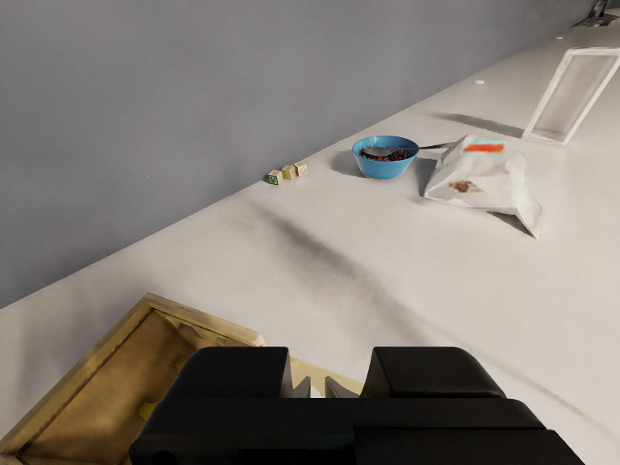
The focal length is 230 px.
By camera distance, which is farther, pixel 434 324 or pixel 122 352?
pixel 434 324

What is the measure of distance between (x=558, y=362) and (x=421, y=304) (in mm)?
162

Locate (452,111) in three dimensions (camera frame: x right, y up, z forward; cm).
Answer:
(61.7, 52.3, 99.8)

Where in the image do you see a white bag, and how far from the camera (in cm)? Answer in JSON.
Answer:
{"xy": [462, 181], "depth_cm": 51.4}

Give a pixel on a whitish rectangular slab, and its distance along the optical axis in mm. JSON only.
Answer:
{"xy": [551, 126], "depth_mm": 726}

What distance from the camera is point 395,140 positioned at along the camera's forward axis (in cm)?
68.0

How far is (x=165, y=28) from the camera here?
1.323ft

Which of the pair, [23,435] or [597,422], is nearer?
[23,435]

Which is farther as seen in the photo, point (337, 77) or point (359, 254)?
point (337, 77)

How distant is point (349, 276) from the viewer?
16.12 inches

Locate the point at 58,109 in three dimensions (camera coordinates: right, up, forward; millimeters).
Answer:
(-393, 192, 360)

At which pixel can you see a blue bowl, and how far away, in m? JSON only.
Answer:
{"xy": [366, 165], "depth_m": 0.606}

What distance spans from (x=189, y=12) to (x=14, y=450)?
0.605 meters

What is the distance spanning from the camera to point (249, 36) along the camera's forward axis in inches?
19.60

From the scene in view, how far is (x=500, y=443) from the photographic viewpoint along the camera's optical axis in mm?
31

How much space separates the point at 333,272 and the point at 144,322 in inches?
11.08

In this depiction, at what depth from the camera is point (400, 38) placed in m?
0.837

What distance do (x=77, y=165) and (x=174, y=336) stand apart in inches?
14.36

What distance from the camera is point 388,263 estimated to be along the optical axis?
1.390ft

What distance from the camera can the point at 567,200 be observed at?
0.511 meters
